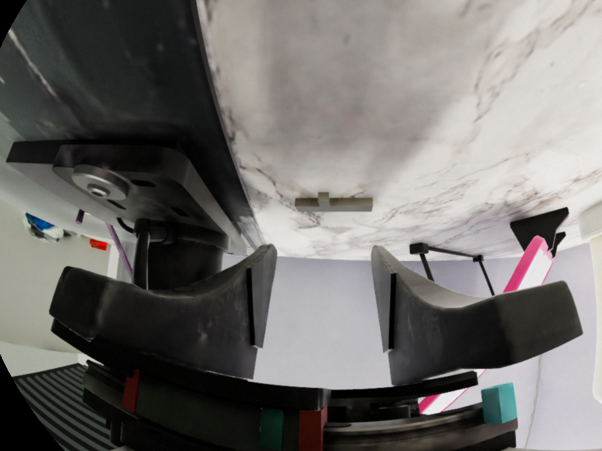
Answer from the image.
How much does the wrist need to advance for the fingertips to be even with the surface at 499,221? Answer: 37mm
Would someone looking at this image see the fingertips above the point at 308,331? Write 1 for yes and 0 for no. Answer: 1
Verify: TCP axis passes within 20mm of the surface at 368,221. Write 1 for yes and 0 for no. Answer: 0
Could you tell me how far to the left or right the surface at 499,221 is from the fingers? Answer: right by 152mm
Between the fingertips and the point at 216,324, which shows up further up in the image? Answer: the fingertips
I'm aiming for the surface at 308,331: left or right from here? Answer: left
